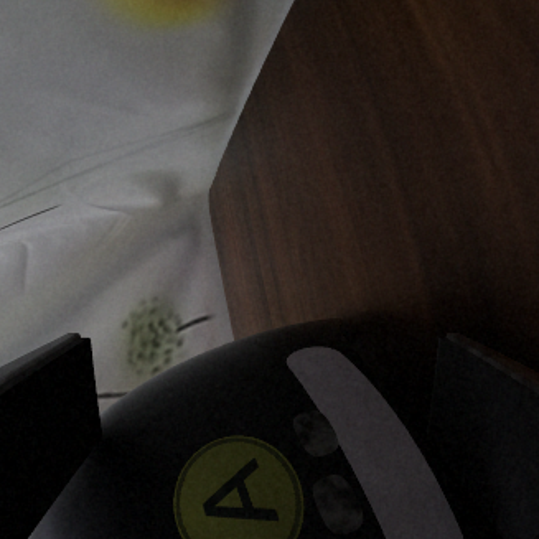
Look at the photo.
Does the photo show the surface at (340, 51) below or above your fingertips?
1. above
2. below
1
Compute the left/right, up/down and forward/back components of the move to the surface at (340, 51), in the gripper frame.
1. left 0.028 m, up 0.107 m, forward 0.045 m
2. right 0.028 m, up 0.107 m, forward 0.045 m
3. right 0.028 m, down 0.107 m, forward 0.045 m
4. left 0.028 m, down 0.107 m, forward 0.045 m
2
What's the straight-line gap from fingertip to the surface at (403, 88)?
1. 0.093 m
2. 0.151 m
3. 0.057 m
1
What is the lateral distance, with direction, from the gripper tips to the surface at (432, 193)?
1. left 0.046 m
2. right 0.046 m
2
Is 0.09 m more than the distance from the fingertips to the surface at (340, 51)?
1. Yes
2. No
2
